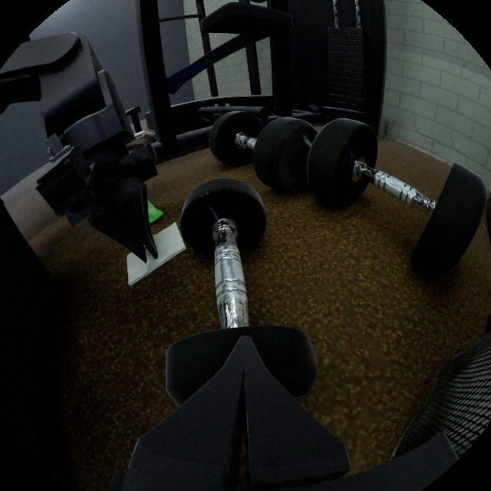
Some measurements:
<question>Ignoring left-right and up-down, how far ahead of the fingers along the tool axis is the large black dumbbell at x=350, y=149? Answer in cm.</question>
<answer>22.7 cm</answer>
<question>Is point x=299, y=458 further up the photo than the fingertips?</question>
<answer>no</answer>
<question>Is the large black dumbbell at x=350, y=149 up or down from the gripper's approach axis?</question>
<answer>up</answer>
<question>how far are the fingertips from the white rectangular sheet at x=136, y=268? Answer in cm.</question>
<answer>16.3 cm</answer>
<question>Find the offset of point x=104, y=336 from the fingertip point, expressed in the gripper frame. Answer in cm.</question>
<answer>18.0 cm to the left, then 9.4 cm down, then 7.8 cm forward</answer>
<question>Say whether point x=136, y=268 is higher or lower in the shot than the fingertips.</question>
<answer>higher</answer>
